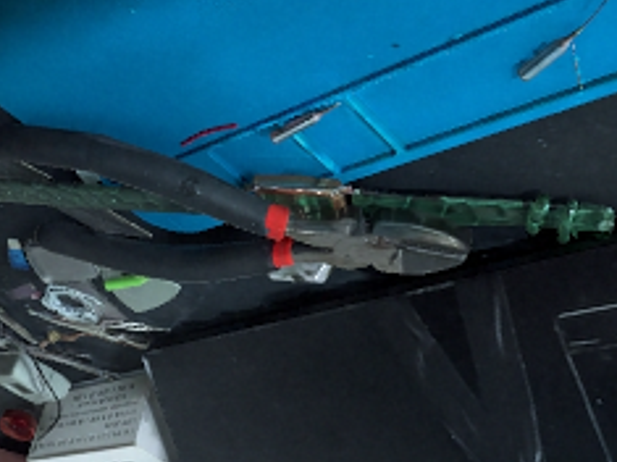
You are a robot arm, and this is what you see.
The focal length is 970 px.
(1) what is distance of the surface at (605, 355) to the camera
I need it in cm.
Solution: 30 cm
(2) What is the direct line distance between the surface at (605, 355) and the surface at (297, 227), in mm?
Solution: 96 mm
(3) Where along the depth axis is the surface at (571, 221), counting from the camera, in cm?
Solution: 29 cm
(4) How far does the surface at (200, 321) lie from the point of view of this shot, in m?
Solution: 0.40 m
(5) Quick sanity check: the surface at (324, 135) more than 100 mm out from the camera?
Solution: Yes
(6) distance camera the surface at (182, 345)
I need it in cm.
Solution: 39 cm
